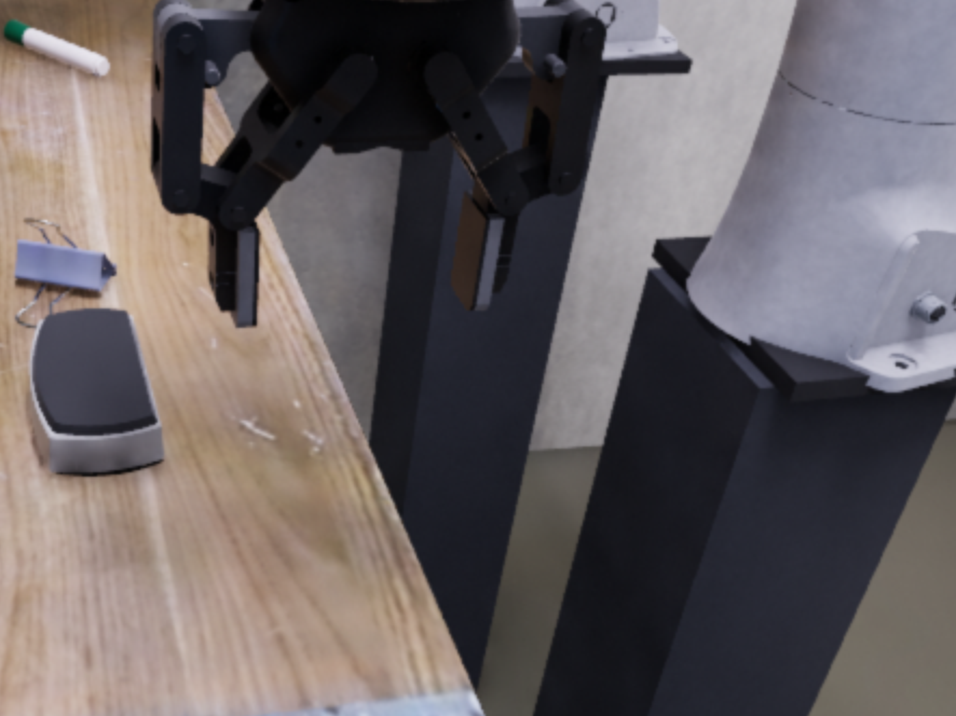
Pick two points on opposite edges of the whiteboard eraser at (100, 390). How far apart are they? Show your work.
Physical size ≈ 5.7 cm
Endpoints: (30, 408), (148, 378)
Size in the image = √((148 - 30)² + (408 - 378)²) = 122 px
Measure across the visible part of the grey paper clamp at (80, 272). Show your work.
Physical size ≈ 5.8 cm
Endpoints: (15, 272), (116, 272)
Size in the image = 116 - 15 = 101 px
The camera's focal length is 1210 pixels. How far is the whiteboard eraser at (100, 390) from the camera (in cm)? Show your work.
Distance from the camera = focal length × physical size / size in the image = 1210 × 5.7 / 122 = 56.5 cm
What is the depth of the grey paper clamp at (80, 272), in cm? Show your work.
Distance from the camera = focal length × physical size / size in the image = 1210 × 5.8 / 101 = 69.5 cm
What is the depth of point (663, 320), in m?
0.774
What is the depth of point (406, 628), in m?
0.503
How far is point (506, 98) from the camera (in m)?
1.088
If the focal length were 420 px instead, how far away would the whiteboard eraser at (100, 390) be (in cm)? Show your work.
Distance from the camera = focal length × physical size / size in the image = 420 × 5.7 / 122 = 19.6 cm
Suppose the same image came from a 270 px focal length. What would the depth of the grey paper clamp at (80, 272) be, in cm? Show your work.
Distance from the camera = focal length × physical size / size in the image = 270 × 5.8 / 101 = 15.5 cm
